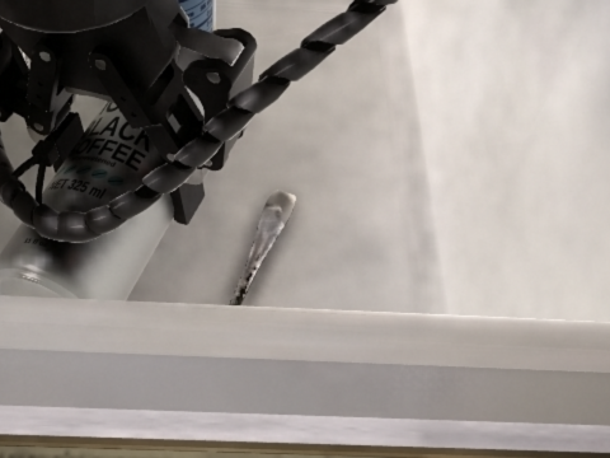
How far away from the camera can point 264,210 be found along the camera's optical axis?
0.50 meters

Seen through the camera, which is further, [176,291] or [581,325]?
[176,291]

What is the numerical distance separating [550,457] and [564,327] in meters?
0.03

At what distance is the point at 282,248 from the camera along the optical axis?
49.4 cm

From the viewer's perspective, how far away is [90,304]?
174mm

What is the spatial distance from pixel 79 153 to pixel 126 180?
29 mm

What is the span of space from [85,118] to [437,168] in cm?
20.8

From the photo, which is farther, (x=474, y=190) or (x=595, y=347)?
(x=474, y=190)

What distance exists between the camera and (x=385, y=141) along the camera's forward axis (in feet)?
1.80

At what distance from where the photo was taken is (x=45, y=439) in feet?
0.50

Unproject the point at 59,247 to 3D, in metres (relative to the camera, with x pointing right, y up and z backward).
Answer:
(-0.103, -0.008, -0.382)

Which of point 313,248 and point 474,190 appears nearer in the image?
point 474,190

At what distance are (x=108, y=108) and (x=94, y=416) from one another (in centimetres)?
30.1

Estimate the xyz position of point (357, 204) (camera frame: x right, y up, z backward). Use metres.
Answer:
(0.030, 0.014, -0.517)

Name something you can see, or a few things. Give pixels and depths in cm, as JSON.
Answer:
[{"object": "silver utensil", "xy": [270, 216], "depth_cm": 49.9}]

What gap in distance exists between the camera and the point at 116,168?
1.343 feet

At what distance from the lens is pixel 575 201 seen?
33.1 cm

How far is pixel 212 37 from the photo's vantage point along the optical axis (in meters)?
0.36
